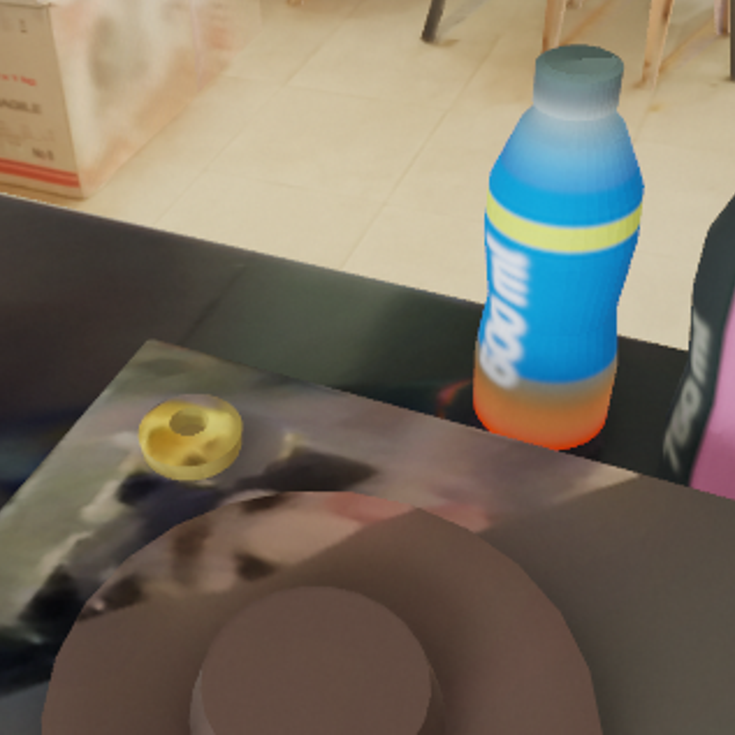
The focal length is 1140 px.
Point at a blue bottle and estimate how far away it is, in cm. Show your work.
Pixel: (571, 260)
Endpoints: (487, 269), (623, 285)
Apparent span = √((623 - 487)² + (285 - 269)²) = 137 px
Real span ≈ 5.9 cm
Distance from the camera = focal length · real span / apparent span = 1140 · 5.9 / 137 = 49.1 cm
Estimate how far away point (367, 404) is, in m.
0.473
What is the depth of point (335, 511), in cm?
41.1
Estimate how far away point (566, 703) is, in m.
0.343
